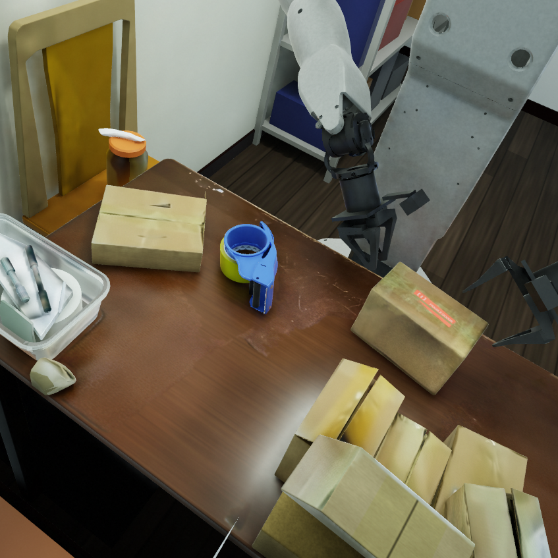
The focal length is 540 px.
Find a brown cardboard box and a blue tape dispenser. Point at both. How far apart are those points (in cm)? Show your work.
Brown cardboard box: pixel (402, 321), depth ≈ 85.6 cm
Blue tape dispenser: pixel (263, 283), depth ≈ 88.2 cm
Gap in the image plane ≈ 22.9 cm
Depth gap = 88.2 - 85.6 = 2.6 cm
Straight-line distance = sqrt(gap in the image plane^2 + depth gap^2) = sqrt(22.9^2 + 2.6^2) = 23.0 cm
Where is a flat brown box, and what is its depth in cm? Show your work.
Pixel: (166, 234)
Edges: (96, 223), (204, 232)
Apparent size = sqrt((204 - 96)^2 + (232 - 223)^2) = 108 px
Physical size ≈ 18.7 cm
Distance from the camera = focal length * physical size / apparent size = 540 * 18.7 / 108 = 93.5 cm
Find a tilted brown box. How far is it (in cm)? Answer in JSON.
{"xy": [370, 507], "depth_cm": 53.4}
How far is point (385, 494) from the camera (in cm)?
54.4
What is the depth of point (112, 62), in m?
1.456
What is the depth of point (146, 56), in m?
1.570
